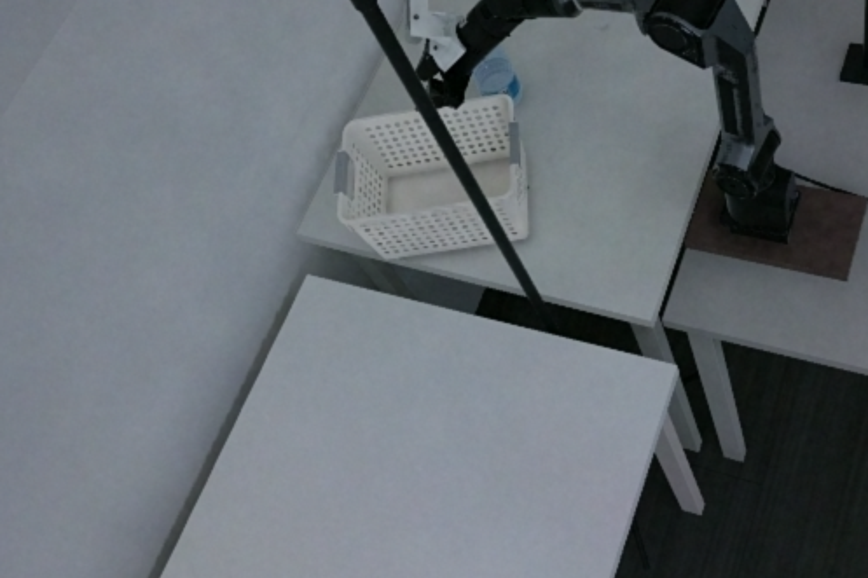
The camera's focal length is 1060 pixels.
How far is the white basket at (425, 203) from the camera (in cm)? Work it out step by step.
Physical span ≈ 22.9 cm
Edges: (352, 120), (430, 252)
Span in pixels = sqrt((430 - 352)^2 + (252 - 120)^2) = 153 px
Depth = focal length * physical span / span in pixels = 1060 * 22.9 / 153 = 158.7 cm
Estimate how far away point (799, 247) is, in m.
1.51
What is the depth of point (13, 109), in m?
1.16
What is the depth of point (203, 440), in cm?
158.7
